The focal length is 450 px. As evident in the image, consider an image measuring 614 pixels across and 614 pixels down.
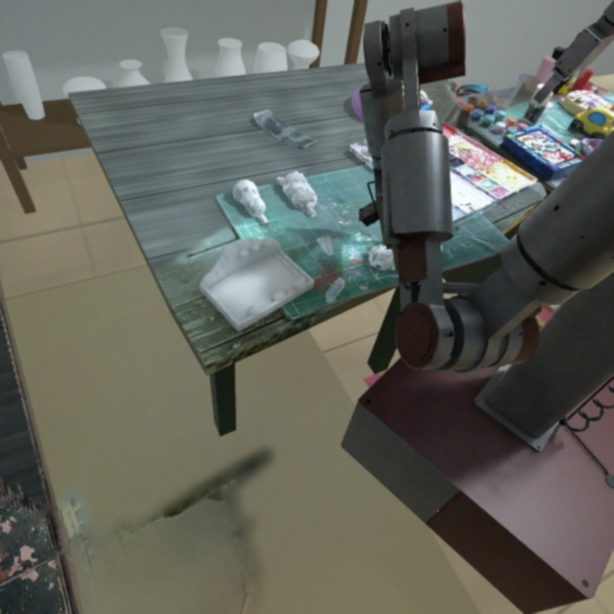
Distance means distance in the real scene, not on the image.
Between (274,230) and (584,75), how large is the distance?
4.829 ft

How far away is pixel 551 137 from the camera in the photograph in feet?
4.41

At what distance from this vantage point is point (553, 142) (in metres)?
1.33

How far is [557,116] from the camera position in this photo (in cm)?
152.8

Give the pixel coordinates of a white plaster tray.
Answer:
[240,298]

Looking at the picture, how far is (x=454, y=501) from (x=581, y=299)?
0.51m

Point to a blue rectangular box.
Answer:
[548,154]

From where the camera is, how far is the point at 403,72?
486 millimetres

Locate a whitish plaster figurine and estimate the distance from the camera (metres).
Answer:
[298, 196], 0.802 metres

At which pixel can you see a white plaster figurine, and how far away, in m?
(247, 194), 0.787 m

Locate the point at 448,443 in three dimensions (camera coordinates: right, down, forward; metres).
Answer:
(0.320, 0.310, 1.029)

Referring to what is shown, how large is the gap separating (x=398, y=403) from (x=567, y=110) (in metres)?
1.21

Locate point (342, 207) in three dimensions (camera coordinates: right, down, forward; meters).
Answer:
(0.064, -0.182, 0.833)

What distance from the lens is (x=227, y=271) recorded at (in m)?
0.67

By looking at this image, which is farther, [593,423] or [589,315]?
[593,423]

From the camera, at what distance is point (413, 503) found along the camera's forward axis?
114.3 centimetres

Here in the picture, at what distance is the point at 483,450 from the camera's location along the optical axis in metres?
1.03

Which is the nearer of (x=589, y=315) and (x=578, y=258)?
(x=578, y=258)

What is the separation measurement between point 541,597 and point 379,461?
1.405 feet

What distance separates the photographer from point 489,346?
0.47 metres

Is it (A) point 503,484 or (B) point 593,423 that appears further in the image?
(B) point 593,423

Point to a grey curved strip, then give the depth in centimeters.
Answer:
(296,139), 96.4 centimeters
